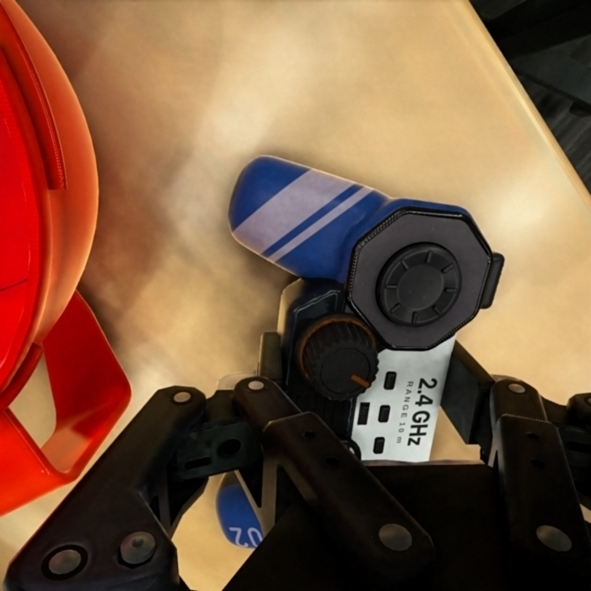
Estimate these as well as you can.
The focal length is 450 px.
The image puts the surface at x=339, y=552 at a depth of 0.07 m.
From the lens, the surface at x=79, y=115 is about 0.11 m away.
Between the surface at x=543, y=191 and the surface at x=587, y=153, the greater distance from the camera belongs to the surface at x=587, y=153.
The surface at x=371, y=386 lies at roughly 0.15 m from the camera.
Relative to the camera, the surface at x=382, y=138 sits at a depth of 0.16 m.
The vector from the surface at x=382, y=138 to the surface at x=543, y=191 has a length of 0.07 m.
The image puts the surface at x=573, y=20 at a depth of 0.63 m.
